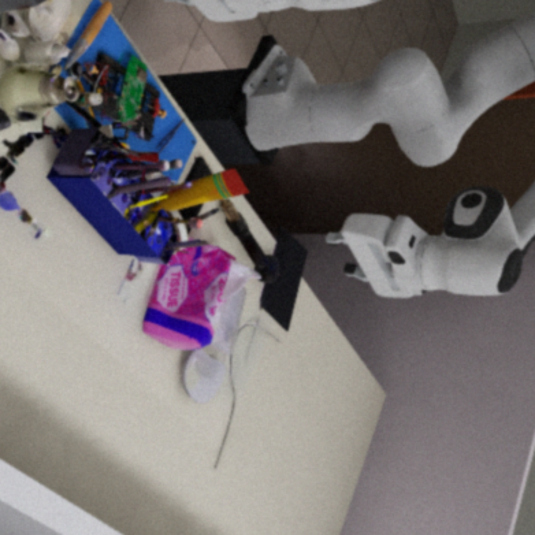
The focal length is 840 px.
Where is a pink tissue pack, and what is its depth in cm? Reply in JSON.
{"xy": [192, 274], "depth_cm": 154.4}
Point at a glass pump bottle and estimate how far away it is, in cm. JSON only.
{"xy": [11, 90], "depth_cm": 119.5}
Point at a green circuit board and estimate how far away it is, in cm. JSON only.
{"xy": [134, 82], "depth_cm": 141.5}
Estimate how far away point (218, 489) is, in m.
1.782
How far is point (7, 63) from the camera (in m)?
1.225
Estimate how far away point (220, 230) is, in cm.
169.3
